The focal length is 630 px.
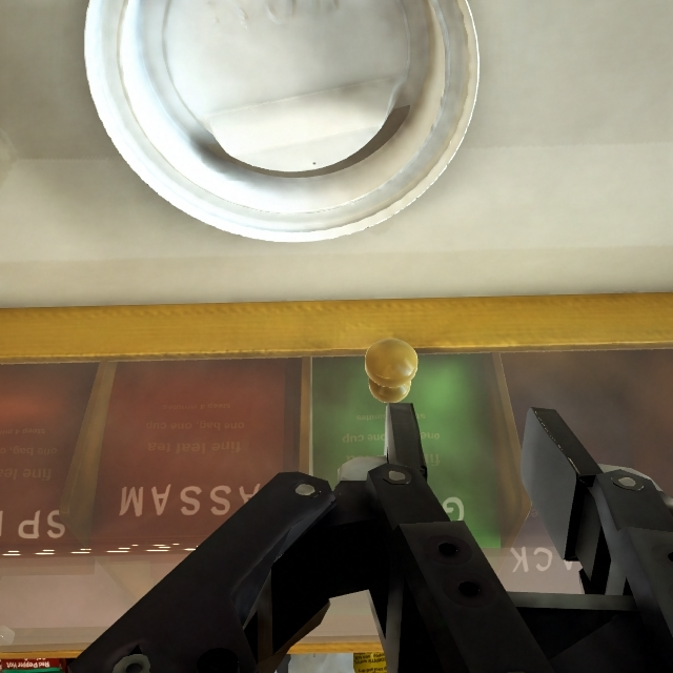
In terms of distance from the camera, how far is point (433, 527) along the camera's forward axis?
10.3 centimetres

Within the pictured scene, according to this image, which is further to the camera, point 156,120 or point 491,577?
point 156,120

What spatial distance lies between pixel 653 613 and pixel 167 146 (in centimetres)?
15.4

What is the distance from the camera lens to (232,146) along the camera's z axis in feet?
0.58

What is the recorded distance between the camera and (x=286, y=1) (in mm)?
153

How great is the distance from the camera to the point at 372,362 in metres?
0.20

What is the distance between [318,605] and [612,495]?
6.0cm

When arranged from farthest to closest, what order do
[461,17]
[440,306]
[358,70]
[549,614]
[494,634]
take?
[440,306] > [358,70] > [461,17] > [549,614] > [494,634]

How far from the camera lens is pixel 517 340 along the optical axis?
0.22 metres

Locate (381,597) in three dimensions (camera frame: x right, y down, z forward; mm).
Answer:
(9, 52, 125)

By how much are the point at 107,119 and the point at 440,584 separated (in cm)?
13.4

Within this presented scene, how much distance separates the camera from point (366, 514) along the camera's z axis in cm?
12.3

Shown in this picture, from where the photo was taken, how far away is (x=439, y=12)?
143 mm

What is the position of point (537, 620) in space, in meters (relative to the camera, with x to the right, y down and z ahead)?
(0.032, 0.046, 0.102)

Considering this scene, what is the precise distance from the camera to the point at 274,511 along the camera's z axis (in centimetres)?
11.3

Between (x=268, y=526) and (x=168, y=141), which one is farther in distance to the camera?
(x=168, y=141)

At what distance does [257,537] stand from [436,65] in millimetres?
124
